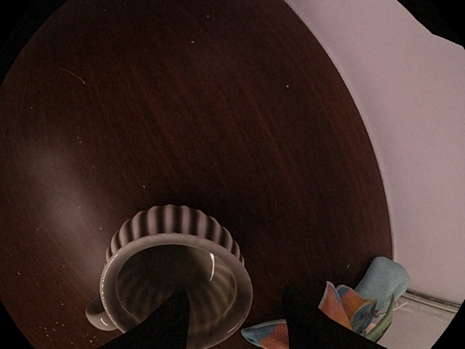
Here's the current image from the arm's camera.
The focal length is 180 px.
* **the green towel at pixel (393,297) lateral position vs fingertips:** 24.9 cm right
* **closest to claw, the spot at pixel (283,51) or the spot at pixel (424,160):** the spot at pixel (283,51)
* **gripper tip distance to the spot at pixel (221,272):** 6.7 cm
* **the green towel at pixel (393,297) depth estimate:** 15.5 cm
